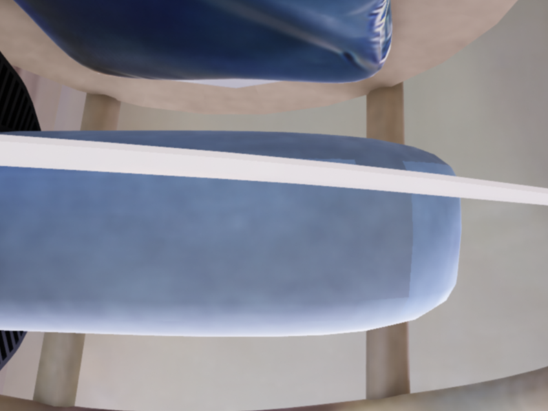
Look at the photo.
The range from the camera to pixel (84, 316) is 127 mm.
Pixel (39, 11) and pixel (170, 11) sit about 94 mm from each other.
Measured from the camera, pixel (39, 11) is 418 mm away.
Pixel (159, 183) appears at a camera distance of 123 mm.
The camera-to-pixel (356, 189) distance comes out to 124 mm.
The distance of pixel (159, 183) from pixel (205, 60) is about 342 mm.
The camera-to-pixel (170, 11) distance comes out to 391 mm.
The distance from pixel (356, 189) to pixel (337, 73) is 352 mm.
